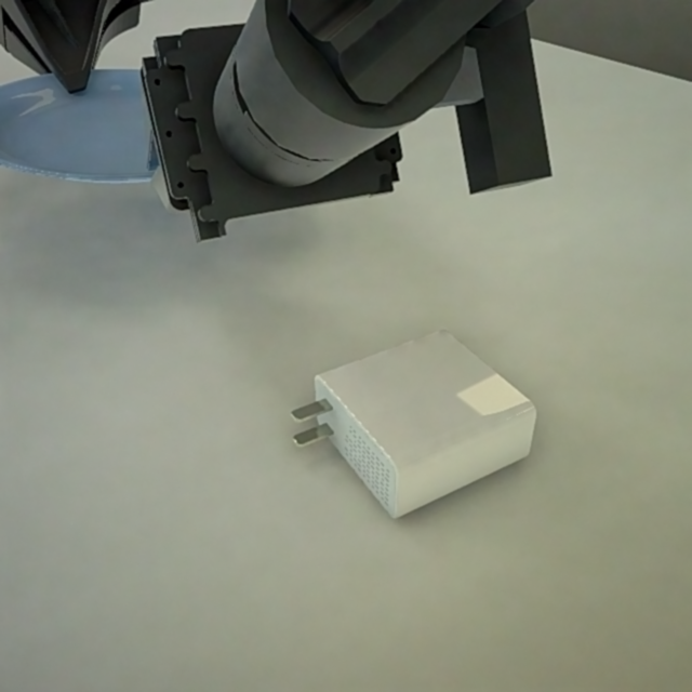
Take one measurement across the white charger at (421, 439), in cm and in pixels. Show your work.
Real size ≈ 6.1 cm
Edge pixels: (380, 352), (447, 494)
Apparent size = √((447 - 380)² + (494 - 352)²) = 157 px
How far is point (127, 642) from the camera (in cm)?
21.4
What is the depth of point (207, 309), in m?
0.360
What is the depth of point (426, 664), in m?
0.207
